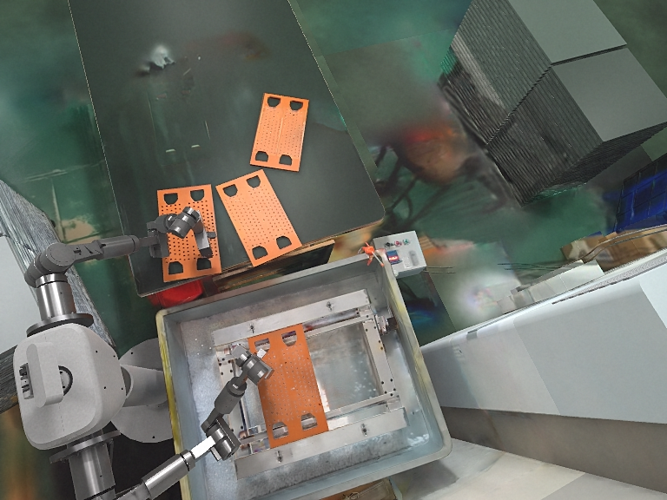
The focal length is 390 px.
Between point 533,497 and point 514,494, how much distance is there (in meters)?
0.081

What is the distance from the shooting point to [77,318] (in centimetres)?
120.1

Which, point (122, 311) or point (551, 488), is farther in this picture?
point (122, 311)

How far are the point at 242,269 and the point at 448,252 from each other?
1591 millimetres

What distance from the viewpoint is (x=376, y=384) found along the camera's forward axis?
1.787 meters

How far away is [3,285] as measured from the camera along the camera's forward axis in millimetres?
1588

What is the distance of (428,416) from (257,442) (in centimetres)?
72.0

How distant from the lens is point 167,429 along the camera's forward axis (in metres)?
1.938

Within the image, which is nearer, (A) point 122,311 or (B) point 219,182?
(B) point 219,182

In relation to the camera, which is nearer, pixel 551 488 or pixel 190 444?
pixel 551 488

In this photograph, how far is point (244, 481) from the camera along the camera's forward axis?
1.643m

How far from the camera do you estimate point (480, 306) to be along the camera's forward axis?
2.662m

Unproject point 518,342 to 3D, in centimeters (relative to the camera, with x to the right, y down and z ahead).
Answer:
(60.0, 29.9, 126.5)

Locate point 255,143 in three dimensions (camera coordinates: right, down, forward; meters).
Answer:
(-0.392, -0.536, 1.970)

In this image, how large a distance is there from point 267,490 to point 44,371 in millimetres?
1078

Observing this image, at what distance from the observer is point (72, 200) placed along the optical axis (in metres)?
2.568

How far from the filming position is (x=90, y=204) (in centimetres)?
257.5
